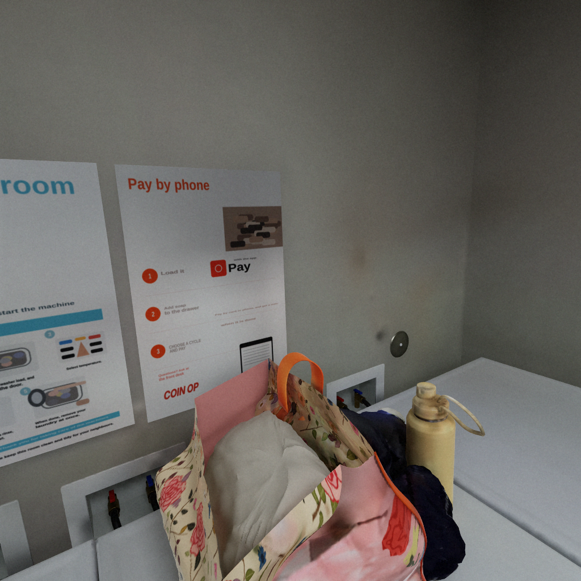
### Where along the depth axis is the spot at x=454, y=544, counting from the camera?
51.7 cm

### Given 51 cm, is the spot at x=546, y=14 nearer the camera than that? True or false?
false

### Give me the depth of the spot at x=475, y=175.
139.2 cm

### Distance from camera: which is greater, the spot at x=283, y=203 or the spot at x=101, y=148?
the spot at x=283, y=203

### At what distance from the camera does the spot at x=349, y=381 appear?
118.4 cm

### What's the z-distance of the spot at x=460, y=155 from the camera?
133.6 cm

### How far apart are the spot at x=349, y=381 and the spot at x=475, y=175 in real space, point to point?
98.7 cm

